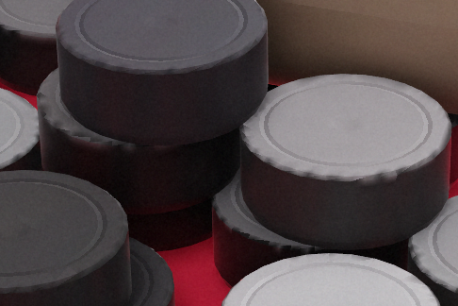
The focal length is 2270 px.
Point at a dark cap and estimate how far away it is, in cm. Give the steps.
Position in the image: (128, 31)
Endpoints: (57, 62), (267, 58)
Size in pixels = √((267 − 57)² + (62 − 58)²) = 210 px
Physical size ≈ 3.4 cm
Depth = focal length × physical size ÷ size in pixels = 2270 × 3.4 ÷ 210 = 36.8 cm
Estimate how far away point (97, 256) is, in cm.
34.0
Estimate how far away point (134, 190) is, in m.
0.372
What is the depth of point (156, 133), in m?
0.365
